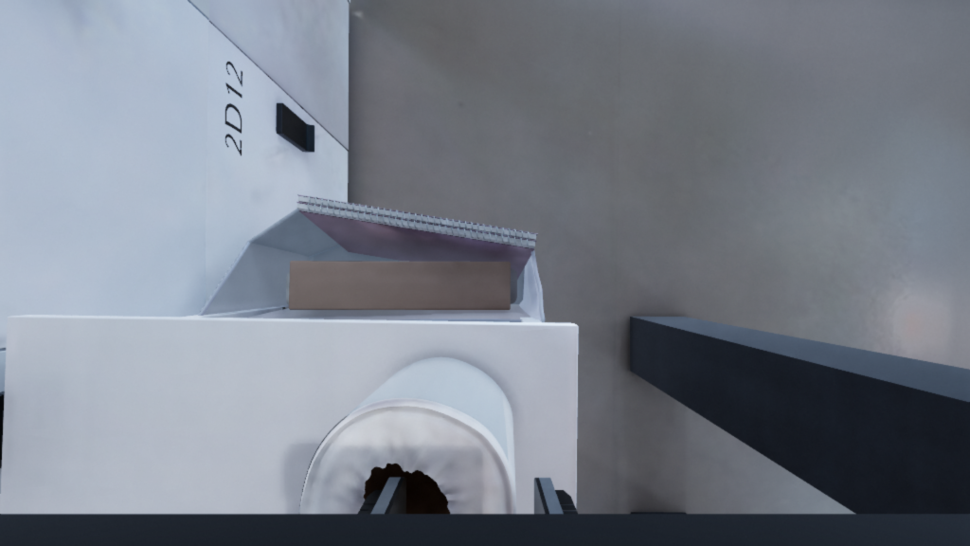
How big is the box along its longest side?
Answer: Roughly 0.272 m.
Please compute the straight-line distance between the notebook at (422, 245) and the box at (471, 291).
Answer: 0.114 m
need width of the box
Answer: 0.059 m
